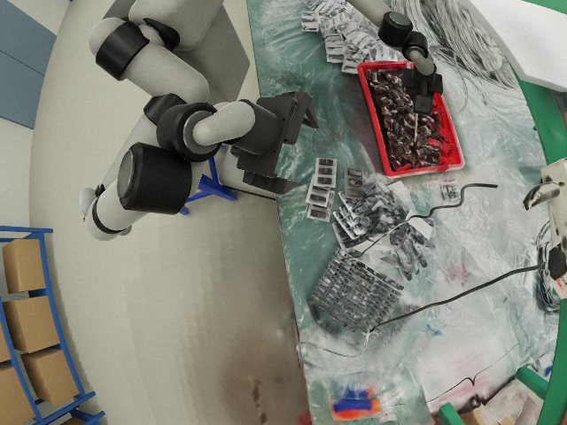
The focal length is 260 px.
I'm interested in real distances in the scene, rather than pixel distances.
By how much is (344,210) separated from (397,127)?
0.28 m

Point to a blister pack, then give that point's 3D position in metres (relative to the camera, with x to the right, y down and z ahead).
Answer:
(314, 210), at (0.084, -0.006, 0.715)

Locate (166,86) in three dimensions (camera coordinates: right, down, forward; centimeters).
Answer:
(-18.8, -20.4, 35.8)

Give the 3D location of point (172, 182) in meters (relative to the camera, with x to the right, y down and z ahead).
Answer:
(-0.098, -0.026, 0.214)

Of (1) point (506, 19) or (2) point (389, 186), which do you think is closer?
(1) point (506, 19)

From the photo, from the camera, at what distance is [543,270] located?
55.9cm

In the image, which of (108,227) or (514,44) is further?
(108,227)

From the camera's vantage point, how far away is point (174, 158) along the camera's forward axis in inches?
8.71

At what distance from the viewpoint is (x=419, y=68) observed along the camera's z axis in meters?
0.45

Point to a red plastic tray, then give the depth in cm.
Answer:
[365,67], 68.7 cm

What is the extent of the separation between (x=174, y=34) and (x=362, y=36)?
0.62 metres

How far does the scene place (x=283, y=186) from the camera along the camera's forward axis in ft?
1.06

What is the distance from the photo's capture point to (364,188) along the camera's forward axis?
2.284 ft

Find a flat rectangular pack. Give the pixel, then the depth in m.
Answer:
[350,190], 0.670 m

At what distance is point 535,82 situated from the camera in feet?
0.56

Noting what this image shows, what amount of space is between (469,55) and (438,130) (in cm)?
37.5

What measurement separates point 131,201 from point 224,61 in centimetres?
49.2

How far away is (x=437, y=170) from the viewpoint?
621 millimetres

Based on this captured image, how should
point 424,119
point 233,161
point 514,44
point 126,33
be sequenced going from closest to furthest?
point 514,44 → point 126,33 → point 424,119 → point 233,161

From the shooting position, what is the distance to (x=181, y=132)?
213 millimetres
